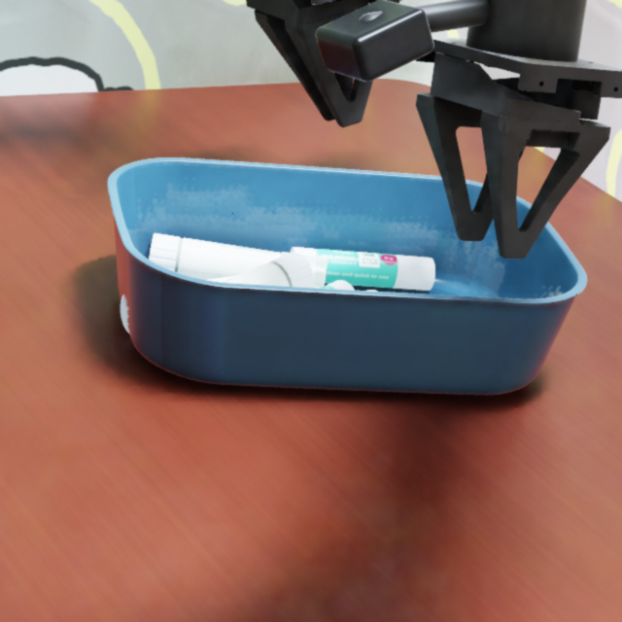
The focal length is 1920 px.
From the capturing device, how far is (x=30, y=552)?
793mm

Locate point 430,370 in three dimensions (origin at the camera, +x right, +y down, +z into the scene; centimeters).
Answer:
(6.0, 3.0, 96.2)

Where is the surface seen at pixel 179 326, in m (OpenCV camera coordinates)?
(-0.064, 0.007, 0.927)

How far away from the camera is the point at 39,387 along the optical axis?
3.022ft

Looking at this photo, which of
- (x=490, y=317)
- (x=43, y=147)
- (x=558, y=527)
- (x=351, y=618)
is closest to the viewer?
(x=351, y=618)

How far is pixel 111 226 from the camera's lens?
1.11 m

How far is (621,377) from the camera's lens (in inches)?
40.62

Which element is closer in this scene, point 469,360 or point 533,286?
point 469,360

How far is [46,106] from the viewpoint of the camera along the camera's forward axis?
127.0 centimetres

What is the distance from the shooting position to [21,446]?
869 mm

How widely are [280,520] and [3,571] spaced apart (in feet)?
0.43

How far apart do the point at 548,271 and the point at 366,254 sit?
10.7cm

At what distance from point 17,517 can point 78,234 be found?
1.002 feet

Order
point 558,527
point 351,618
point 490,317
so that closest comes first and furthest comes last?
point 351,618 → point 558,527 → point 490,317

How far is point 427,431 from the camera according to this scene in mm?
942

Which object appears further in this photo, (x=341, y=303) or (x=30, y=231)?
(x=30, y=231)

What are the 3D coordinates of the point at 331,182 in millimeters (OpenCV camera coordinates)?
(12, -72, 1069)

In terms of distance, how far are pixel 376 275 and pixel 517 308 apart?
0.14 meters

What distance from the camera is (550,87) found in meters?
0.92

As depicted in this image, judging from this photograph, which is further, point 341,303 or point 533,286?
point 533,286

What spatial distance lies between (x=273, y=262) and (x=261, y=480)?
0.16 metres

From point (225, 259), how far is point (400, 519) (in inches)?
8.97

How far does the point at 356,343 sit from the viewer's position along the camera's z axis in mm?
943
